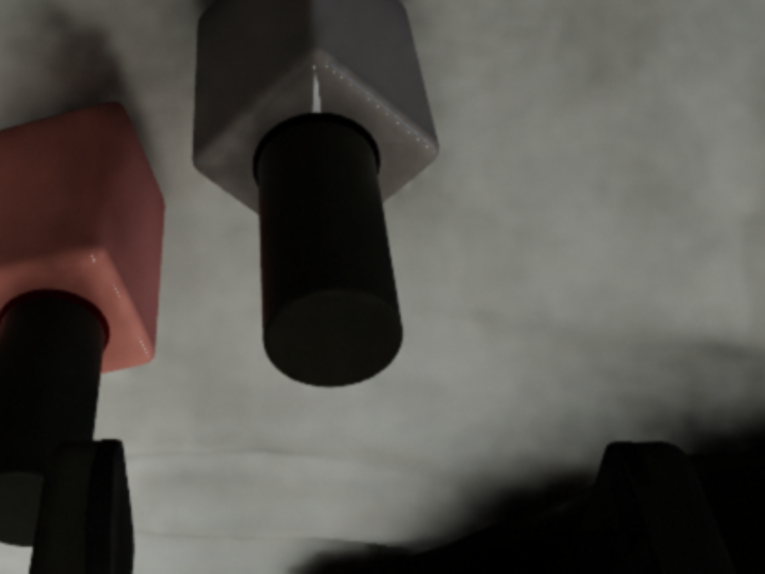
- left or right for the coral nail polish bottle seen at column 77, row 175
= left
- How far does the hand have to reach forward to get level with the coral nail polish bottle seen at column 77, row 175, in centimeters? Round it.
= 8
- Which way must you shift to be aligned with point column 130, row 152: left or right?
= left
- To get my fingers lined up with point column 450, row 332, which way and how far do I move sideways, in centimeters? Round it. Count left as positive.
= -4
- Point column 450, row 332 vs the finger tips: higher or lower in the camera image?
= higher
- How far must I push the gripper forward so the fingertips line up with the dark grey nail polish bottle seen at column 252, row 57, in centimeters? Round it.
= 7
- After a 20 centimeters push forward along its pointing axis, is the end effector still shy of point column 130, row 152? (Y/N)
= N
